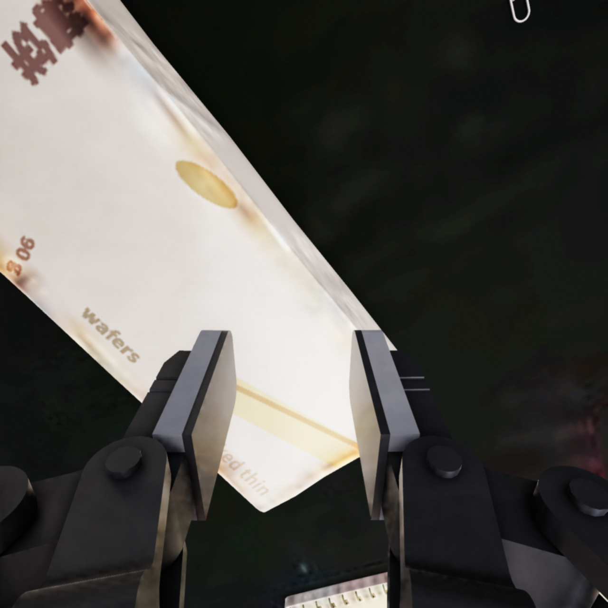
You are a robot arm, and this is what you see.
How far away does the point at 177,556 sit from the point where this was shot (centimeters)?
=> 6.9 centimeters
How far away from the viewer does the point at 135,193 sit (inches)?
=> 5.4 inches
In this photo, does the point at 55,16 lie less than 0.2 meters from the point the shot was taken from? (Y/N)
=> Y
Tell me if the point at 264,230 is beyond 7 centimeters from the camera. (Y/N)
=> Y
